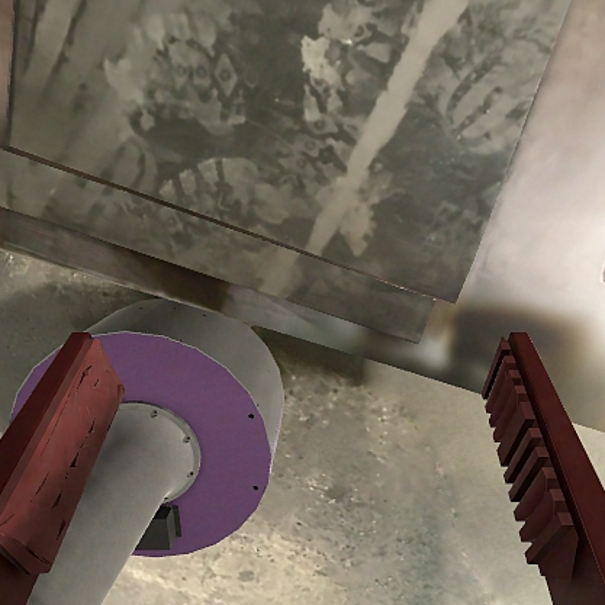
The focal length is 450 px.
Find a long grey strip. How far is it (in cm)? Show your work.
Position in the image: (386, 261)
Opposite edges: (7, 116), (463, 284)
Size in pixels = √((463 - 7)² + (284 - 116)²) = 486 px
Real size ≈ 49.0 cm
Distance from the camera = focal length × real size / size in pixels = 450 × 49.0 / 486 = 45.4 cm
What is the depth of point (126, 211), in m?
0.465
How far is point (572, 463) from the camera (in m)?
0.081
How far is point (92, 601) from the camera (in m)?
0.630
